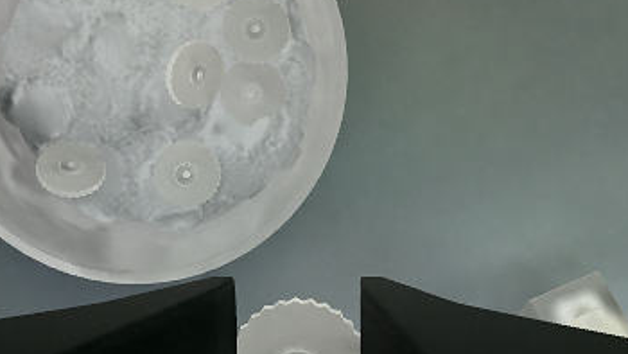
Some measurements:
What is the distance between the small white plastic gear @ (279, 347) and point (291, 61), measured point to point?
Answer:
14.0 cm.
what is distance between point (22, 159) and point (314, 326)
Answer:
16.2 cm.
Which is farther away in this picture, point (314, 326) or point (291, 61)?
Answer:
Point (291, 61).
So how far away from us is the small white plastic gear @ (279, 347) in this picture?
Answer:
11.9 cm.
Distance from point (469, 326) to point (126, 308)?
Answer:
2.7 cm.
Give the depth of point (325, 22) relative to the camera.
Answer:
23.5 cm.
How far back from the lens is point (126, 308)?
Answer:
8.1 cm.
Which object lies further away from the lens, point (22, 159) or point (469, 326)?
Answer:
Point (22, 159).
